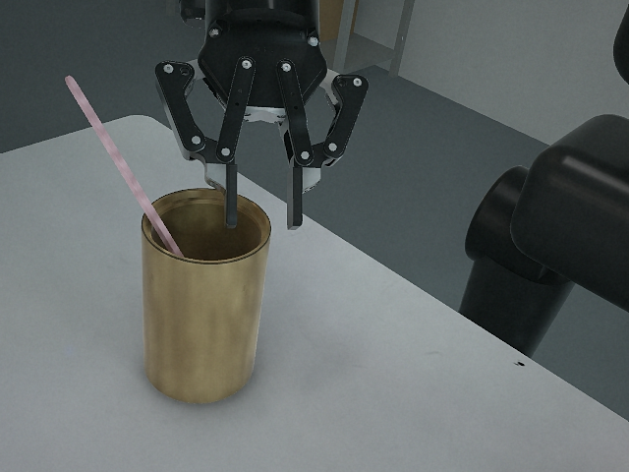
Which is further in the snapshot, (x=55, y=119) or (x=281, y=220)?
(x=55, y=119)

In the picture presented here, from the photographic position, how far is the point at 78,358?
0.50 metres

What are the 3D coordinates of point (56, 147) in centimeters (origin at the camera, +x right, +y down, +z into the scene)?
(-27.7, -9.5, 72.5)

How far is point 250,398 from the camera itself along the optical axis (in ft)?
1.61

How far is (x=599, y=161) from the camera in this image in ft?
2.06

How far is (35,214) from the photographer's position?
2.054ft

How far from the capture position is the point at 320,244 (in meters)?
0.65

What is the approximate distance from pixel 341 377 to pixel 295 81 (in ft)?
0.75

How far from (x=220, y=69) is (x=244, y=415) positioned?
23.8 centimetres

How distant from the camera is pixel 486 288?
2.506 ft

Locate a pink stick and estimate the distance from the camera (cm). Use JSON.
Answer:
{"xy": [156, 225], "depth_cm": 43.1}

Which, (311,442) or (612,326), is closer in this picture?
(311,442)

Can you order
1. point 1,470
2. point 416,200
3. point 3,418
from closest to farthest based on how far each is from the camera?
point 1,470
point 3,418
point 416,200

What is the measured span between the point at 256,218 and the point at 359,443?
0.567 feet

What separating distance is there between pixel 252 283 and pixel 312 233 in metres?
0.24

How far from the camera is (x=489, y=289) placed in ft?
2.49

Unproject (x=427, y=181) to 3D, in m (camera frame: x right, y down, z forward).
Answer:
(0.371, -0.180, 2.224)

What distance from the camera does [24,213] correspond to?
0.62m
